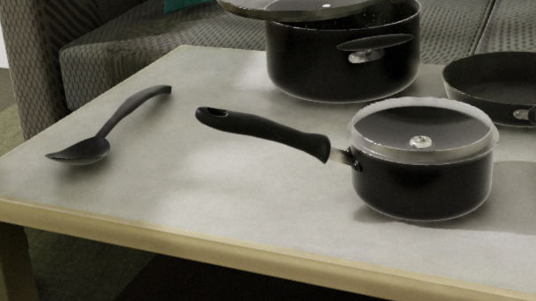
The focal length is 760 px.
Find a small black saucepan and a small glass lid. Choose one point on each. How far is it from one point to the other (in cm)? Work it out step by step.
Small black saucepan: at (394, 185), depth: about 73.0 cm
Small glass lid: at (432, 132), depth: about 80.1 cm
Offset across the image: about 7.2 cm
Depth offset = 80.1 - 73.0 = 7.1 cm
Distance = sqrt(offset across the image^2 + depth offset^2) = sqrt(7.2^2 + 7.1^2) = 10.1 cm
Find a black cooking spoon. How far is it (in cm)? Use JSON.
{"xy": [82, 155], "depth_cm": 92.6}
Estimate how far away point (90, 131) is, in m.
1.006
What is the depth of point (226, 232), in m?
0.751
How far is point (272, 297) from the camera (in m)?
1.113
